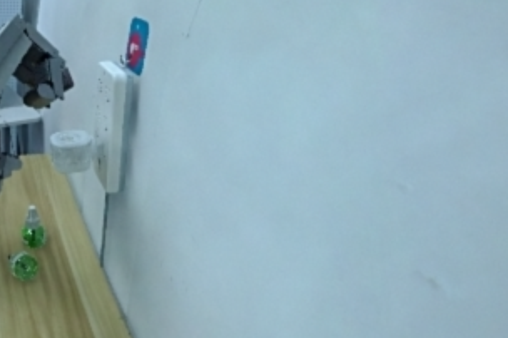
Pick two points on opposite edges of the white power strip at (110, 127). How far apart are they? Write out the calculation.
Physical span ≈ 18.7 cm
Edge pixels: (105, 192), (116, 61)
Span in pixels = √((116 - 105)² + (192 - 61)²) = 131 px
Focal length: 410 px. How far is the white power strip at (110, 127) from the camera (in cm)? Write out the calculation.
Distance = focal length × physical span / span in pixels = 410 × 18.7 / 131 = 58.5 cm
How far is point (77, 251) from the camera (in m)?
0.75
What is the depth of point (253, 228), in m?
0.33
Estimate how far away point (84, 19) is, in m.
0.81
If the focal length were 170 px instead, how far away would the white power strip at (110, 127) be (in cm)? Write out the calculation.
Distance = focal length × physical span / span in pixels = 170 × 18.7 / 131 = 24.3 cm
